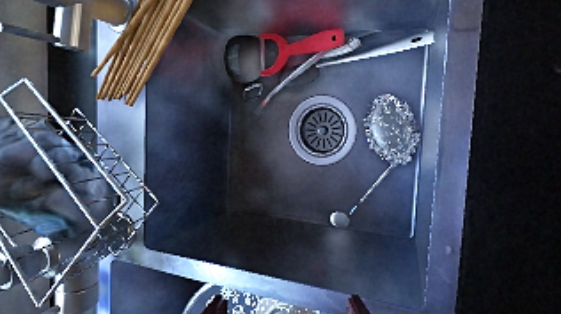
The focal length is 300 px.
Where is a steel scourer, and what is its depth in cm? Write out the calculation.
Position in the image: (384, 123)
Edge pixels: (366, 136), (415, 124)
Size in the image = √((415 − 366)² + (136 − 124)²) = 50 px
Physical size ≈ 7.0 cm
Distance from the camera = focal length × physical size / size in the image = 300 × 7.0 / 50 = 42.0 cm
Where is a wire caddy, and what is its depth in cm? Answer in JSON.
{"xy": [29, 258], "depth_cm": 27.8}
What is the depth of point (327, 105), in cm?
47.8
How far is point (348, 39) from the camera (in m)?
0.453
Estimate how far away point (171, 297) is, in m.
0.504
